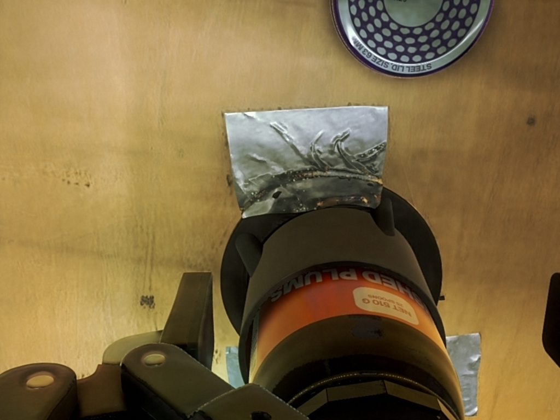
Query: 20 in: is the black holder located at (306, 238) farther than that from the camera? Yes or no?
Result: no
Query: 23 in: is point (233, 167) farther than that from the camera? Yes or no?
Result: no
Query: 6.2 in: is point (213, 133) farther than that from the camera? Yes or no?
Result: yes
Query: 7.3 in: is point (120, 293) farther than that from the camera? Yes or no?
Result: yes
Query: 20 in: is point (37, 345) farther than that from the camera? Yes or no?
Result: no
Query: 6 in: is point (36, 145) farther than that from the camera? Yes or no?
Result: yes
